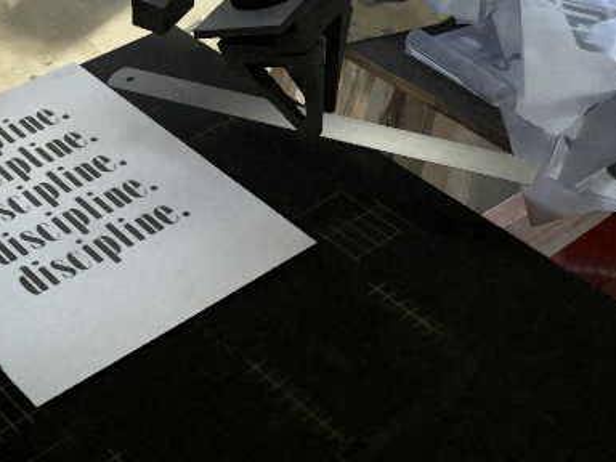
Query: Please report the distance between the lens and the white paper sheet at (116, 268).
A: 0.806 m B: 1.752 m C: 3.809 m D: 0.371 m
Result: A
Query: At what distance from the camera does the silver metal ruler at (334, 122) appear?
A: 0.325 m B: 0.525 m C: 1.369 m D: 0.848 m
Result: D
Query: Checking: how far is point (483, 85) from my camera right now?
A: 0.512 m B: 0.932 m
Result: B
Query: From where this photo was taken, how far away is the dark board at (456, 106)?
A: 0.941 m B: 1.537 m
Result: A
Query: Is the printed sheets at (589, 71) more distant from the camera than 0.5 m?
A: Yes B: No
Result: A
